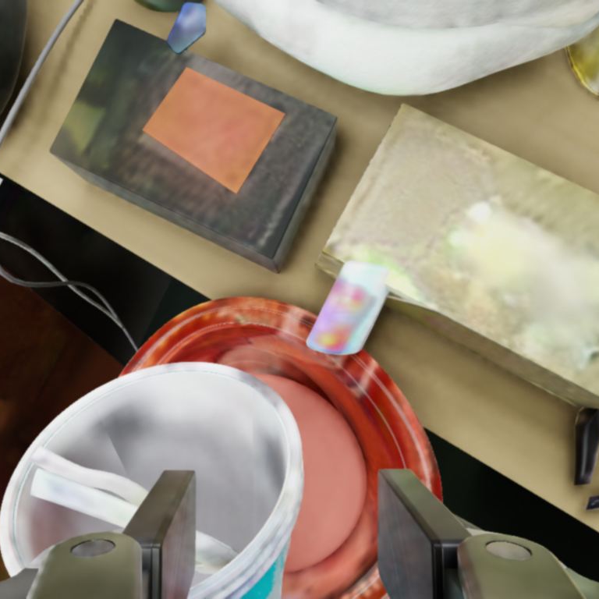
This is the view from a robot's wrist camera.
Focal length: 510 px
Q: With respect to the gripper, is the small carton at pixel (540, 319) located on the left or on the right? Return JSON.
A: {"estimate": "right"}
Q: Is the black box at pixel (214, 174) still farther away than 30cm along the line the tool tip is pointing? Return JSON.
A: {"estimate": false}
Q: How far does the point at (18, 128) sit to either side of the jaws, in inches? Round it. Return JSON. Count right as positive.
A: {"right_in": -6}
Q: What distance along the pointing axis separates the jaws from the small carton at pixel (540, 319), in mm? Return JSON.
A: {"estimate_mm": 131}
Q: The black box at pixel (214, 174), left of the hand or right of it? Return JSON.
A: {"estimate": "left"}
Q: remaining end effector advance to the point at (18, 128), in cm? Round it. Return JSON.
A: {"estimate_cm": 21}
